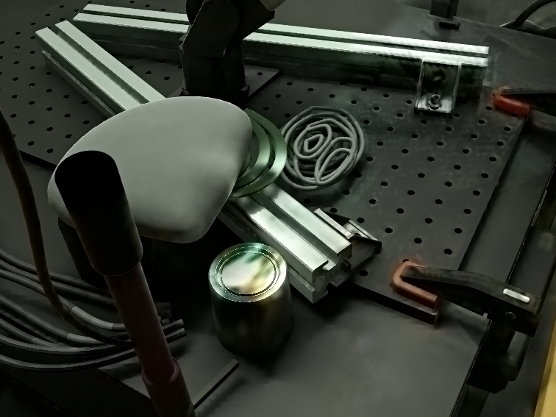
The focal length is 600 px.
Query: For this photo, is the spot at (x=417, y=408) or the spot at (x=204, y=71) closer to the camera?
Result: The spot at (x=417, y=408).
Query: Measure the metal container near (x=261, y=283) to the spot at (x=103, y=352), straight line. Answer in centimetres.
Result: 12.1 centimetres.
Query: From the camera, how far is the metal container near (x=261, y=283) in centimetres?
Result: 40.1 centimetres.
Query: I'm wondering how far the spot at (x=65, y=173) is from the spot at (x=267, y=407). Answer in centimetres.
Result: 24.1 centimetres.
